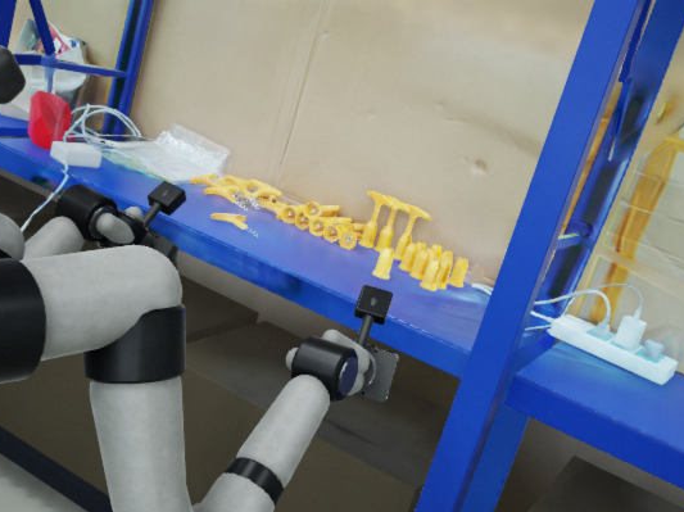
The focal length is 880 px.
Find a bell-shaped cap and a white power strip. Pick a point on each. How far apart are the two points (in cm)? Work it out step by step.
Bell-shaped cap: pixel (386, 257), depth ≈ 162.6 cm
White power strip: pixel (580, 330), depth ≈ 157.7 cm
Difference in the image plane ≈ 36.8 cm
Depth difference = 162.6 − 157.7 = 4.9 cm
Total distance = √(difference in the image plane² + depth difference²) = √(36.8² + 4.9²) = 37.1 cm
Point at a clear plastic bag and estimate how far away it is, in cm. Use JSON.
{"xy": [181, 157], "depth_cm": 204.1}
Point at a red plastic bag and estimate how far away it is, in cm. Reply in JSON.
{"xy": [55, 125], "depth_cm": 184.0}
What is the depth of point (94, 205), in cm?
114.0
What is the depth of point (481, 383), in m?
1.315
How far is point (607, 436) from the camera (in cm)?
127.4
